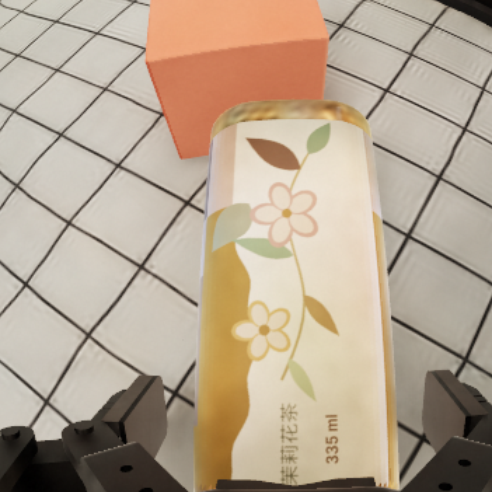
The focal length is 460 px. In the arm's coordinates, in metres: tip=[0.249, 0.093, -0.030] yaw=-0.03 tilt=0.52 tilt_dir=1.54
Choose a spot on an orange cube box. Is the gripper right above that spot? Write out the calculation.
Orange cube box: at (268, 11)
Spot straight below the gripper: (294, 403)
Gap right in the picture ≈ -0.007 m
Gap up in the picture ≈ 0.143 m
Picture right, in the arm's axes = (cos(yaw), sin(yaw)) = (cos(-0.03), sin(-0.03)) = (1.000, -0.030)
Picture up, in the arm's axes = (-sin(yaw), cos(yaw)) = (0.030, 1.000)
Move = gap right · picture right + gap up · picture up = -0.007 · (1.000, -0.030) + 0.143 · (0.030, 1.000) = (-0.003, 0.143) m
Target = tip + move = (0.249, 0.093) + (-0.003, 0.143) = (0.246, 0.236) m
Length of the move = √((-0.003)² + 0.143²) = 0.143 m
Lined up (within 0.02 m)? 0.143 ≥ 0.02, so no
